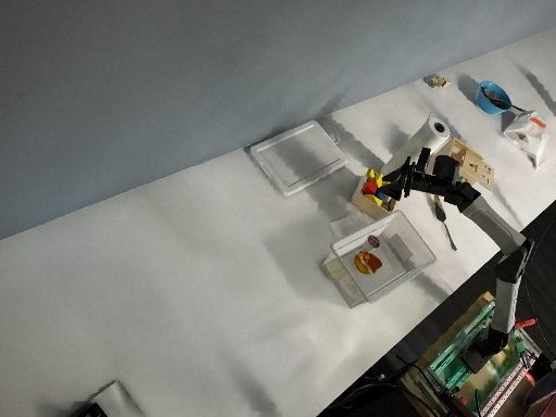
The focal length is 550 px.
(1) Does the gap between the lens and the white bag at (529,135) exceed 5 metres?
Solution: no
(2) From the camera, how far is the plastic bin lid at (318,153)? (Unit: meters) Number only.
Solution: 1.87
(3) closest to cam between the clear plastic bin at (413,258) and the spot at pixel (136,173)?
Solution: spot at pixel (136,173)
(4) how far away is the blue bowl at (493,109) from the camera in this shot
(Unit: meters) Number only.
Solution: 2.45
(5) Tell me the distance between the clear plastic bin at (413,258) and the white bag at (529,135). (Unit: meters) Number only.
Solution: 1.09
